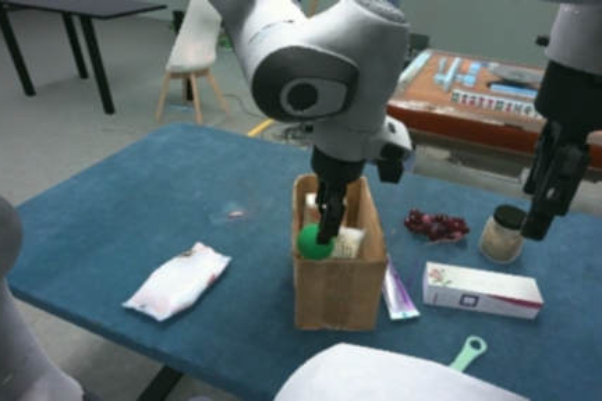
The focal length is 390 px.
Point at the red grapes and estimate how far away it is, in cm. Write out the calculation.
Pixel: (415, 222)
Edge pixels: (404, 221), (465, 234)
Size in the image = √((465 − 404)² + (234 − 221)²) = 62 px
Real size ≈ 13.1 cm
Distance from the camera = focal length × real size / size in the image = 390 × 13.1 / 62 = 82.4 cm
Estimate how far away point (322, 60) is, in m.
0.384
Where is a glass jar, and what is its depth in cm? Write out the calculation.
Pixel: (502, 248)
Edge pixels: (482, 232), (519, 252)
Size in the image = √((519 − 482)² + (252 − 232)²) = 42 px
Real size ≈ 8.0 cm
Distance from the camera = focal length × real size / size in the image = 390 × 8.0 / 42 = 74.3 cm
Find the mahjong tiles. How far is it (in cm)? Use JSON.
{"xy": [480, 99], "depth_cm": 152.2}
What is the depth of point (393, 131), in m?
0.508
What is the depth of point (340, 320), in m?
0.629
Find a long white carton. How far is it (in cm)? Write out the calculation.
Pixel: (471, 288)
Edge pixels: (480, 311), (485, 271)
Size in the image = √((485 − 480)² + (311 − 271)²) = 40 px
Real size ≈ 7.1 cm
Distance from the camera = focal length × real size / size in the image = 390 × 7.1 / 40 = 69.2 cm
